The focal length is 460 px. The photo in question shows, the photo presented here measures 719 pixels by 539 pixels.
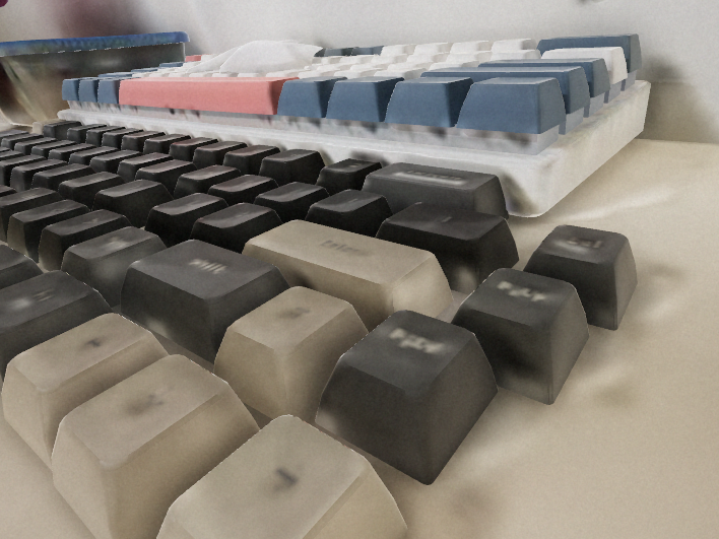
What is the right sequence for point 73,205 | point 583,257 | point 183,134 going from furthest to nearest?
point 183,134 > point 73,205 > point 583,257

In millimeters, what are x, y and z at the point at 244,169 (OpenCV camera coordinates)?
(-37, -33, 153)

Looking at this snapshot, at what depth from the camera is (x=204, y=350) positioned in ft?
0.245

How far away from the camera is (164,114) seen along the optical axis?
217 millimetres

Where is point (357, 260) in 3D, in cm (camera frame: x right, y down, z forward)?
(0.0, -0.2, 8.1)

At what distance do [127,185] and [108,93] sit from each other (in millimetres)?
133

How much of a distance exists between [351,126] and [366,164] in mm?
18

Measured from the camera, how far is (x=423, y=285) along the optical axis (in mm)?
75

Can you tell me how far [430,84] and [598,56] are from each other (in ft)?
0.208

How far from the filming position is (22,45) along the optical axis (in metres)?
0.277

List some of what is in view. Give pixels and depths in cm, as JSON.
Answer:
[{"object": "white blue keyboard", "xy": [526, 109], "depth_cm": 10.3}]

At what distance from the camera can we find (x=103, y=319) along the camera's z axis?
72mm

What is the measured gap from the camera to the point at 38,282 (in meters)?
0.087

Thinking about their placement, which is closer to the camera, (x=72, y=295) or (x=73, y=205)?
(x=72, y=295)

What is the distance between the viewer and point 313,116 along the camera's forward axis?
15.0cm

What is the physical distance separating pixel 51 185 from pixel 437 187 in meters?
0.130

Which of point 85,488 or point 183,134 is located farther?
point 183,134

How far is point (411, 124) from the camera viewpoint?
126mm
